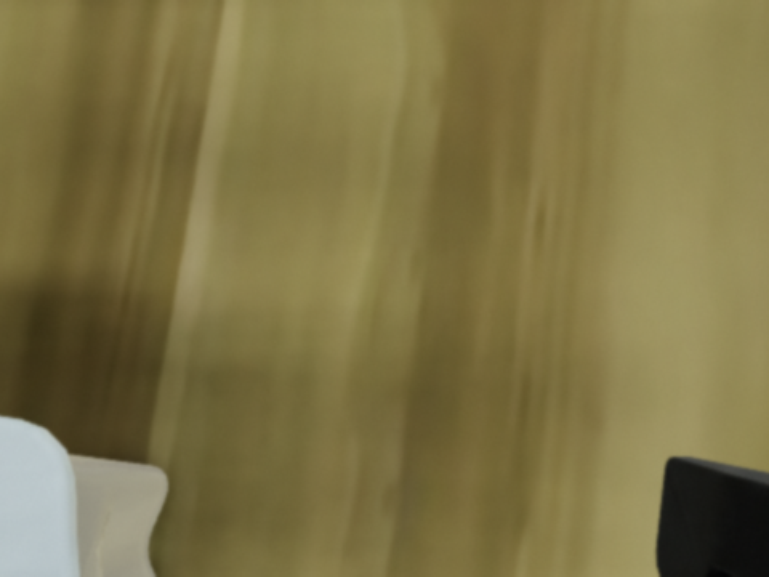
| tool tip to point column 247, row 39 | 9.7 in |
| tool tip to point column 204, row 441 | 7.6 in |
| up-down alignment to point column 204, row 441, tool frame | down by 3.0 in |
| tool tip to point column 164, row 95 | 9.4 in |
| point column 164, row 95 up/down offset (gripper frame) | up by 1.1 in |
